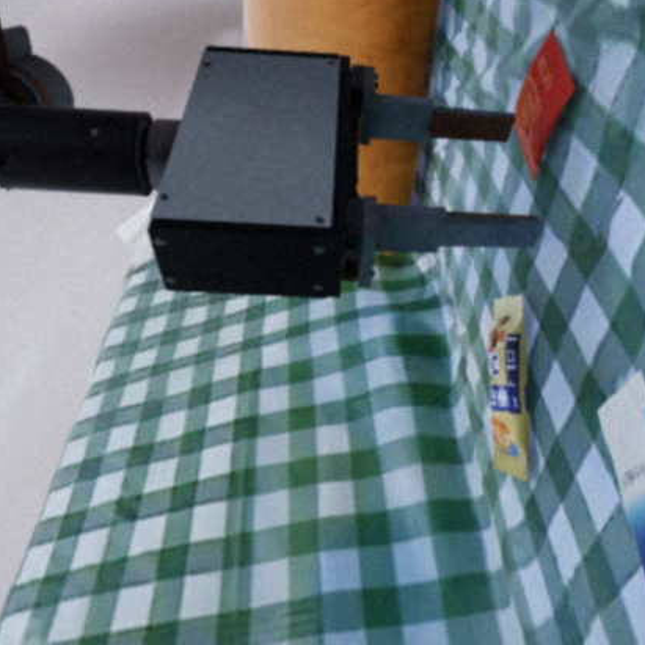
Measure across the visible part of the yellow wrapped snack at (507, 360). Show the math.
Actual size ≈ 11.4 cm
Endpoints: (505, 295), (512, 475)
Apparent size = √((512 - 505)² + (475 - 295)²) = 180 px
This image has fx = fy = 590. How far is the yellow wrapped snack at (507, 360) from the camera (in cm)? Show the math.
Distance from the camera = focal length · actual size / apparent size = 590 · 11.4 / 180 = 37.4 cm
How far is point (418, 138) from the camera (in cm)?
34.3
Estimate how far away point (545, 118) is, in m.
0.332
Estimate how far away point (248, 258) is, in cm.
25.8
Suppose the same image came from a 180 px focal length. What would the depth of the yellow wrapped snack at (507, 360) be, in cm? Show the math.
Distance from the camera = focal length · actual size / apparent size = 180 · 11.4 / 180 = 11.4 cm
